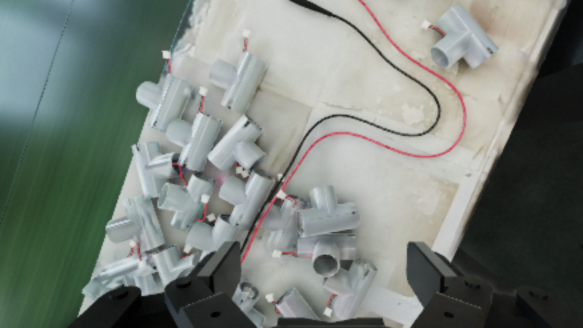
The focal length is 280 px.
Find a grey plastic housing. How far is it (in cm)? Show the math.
Position in the image: (459, 39)
Opposite edges: (437, 20), (476, 66)
Size in pixels = √((476 − 437)² + (66 − 20)²) = 60 px
Physical size ≈ 7.2 cm
Distance = focal length × physical size ÷ size in pixels = 280 × 7.2 ÷ 60 = 33.6 cm
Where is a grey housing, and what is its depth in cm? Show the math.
Position in the image: (200, 144)
Opposite edges: (174, 119), (215, 136)
Size in pixels = √((215 − 174)² + (136 − 119)²) = 44 px
Physical size ≈ 5.8 cm
Distance = focal length × physical size ÷ size in pixels = 280 × 5.8 ÷ 44 = 36.9 cm
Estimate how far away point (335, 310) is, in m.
0.353
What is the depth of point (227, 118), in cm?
38.3
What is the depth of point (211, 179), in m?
0.386
